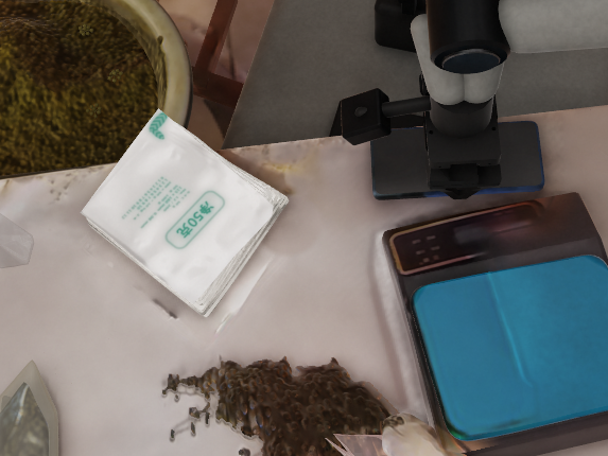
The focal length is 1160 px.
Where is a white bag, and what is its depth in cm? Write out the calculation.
Position in the image: (184, 205)
Edge pixels: (134, 257), (217, 159)
Span in the image = sqrt((217 - 134)^2 + (257 - 159)^2) = 128 px
True span ≈ 12.4 cm
Depth = focal length * true span / span in the image = 1160 * 12.4 / 128 = 112.4 cm
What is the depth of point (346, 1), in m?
1.555
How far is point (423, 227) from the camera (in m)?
1.098
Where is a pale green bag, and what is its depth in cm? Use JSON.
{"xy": [23, 454], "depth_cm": 100.3}
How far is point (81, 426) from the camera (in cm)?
104.4
